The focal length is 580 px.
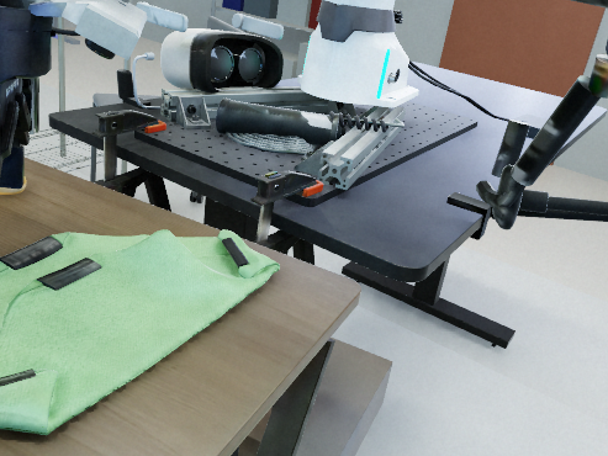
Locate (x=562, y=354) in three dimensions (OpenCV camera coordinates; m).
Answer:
(0.804, 0.392, 1.792)

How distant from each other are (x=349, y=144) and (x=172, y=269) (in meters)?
0.356

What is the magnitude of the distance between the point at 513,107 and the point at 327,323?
104.5 cm

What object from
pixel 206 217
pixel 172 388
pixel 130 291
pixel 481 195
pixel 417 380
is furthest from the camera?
pixel 417 380

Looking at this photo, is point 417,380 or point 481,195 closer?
point 481,195

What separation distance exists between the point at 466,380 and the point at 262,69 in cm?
107.7

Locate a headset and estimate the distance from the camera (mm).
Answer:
(188, 62), 854 mm

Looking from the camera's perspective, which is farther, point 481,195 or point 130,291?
point 481,195

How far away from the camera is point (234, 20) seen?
1020 mm

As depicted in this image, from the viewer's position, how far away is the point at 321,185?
680 mm

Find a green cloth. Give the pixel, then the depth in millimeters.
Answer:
(43, 328), 423 millimeters

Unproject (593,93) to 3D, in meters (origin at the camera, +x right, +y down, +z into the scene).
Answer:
(0.259, -0.121, 0.510)

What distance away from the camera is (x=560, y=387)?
1.637m

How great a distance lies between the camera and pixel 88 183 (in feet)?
2.191

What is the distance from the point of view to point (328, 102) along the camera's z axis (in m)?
1.001

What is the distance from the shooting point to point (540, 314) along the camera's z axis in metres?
1.993

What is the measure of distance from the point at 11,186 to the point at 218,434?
0.982 ft

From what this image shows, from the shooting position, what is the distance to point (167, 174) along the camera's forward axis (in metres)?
0.728

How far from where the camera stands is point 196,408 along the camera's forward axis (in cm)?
37.8
